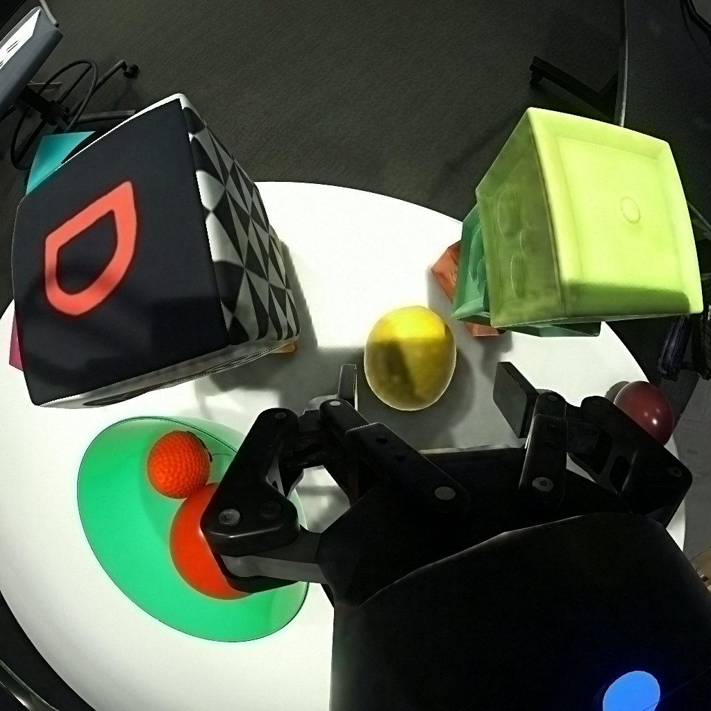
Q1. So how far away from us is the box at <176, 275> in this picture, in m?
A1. 0.07 m

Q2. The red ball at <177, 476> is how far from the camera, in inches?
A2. 7 in

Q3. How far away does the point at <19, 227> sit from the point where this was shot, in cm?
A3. 7 cm

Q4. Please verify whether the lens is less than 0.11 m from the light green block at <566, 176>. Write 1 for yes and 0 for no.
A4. 1

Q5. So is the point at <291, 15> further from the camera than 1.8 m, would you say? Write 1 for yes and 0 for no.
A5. 0

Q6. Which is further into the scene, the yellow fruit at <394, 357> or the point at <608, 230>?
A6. the yellow fruit at <394, 357>

